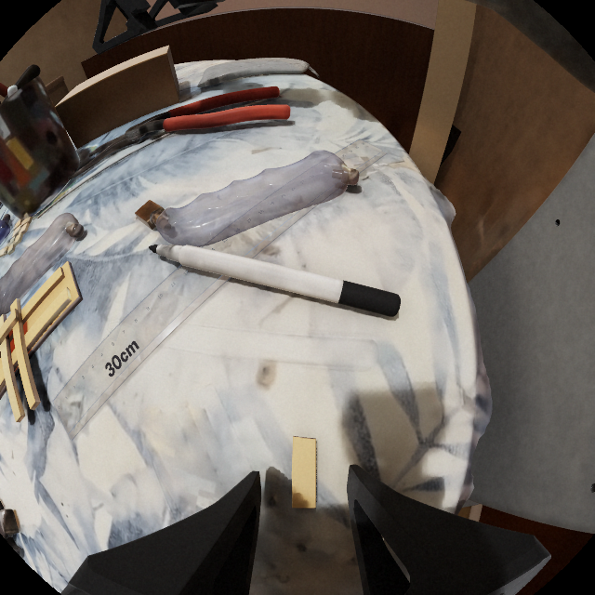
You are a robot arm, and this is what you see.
(1) How do I reposition the tool tip sideways and up or down so it's aimed at the large mosaic container at [38, 171]? Use a full sentence.
Solution: Centering the claw on the large mosaic container at [38, 171] means moving it 264 millimetres left and 196 millimetres up.
(2) In the wrist camera image, does the gripper need to move up or down to point straight at the clear ruler at [95, 369]? Use a full sentence.
Solution: To aim directly at the clear ruler at [95, 369], the end effector must shift, in its own camera frame, up.
(3) Looking at the image, does the plain brown box at [153, 69] sit to the right of the end effector? Yes or no?
Solution: no
(4) Estimate the straight-line distance from the gripper tips to the red-handled pliers at [181, 122]. Use a full sentence.
Solution: Distance from the claw tips to the red-handled pliers at [181, 122] is estimated at 294 millimetres.
(5) left or right for the translucent glass cutter at [263, 204]
Use a full sentence.
Solution: With respect to the fingers, the translucent glass cutter at [263, 204] is located on the left.
(6) I need the distance between the fingertips and pixel [512, 323]. Use a full sentence.
Solution: From the end effector fingertips to pixel [512, 323] it is 154 millimetres.
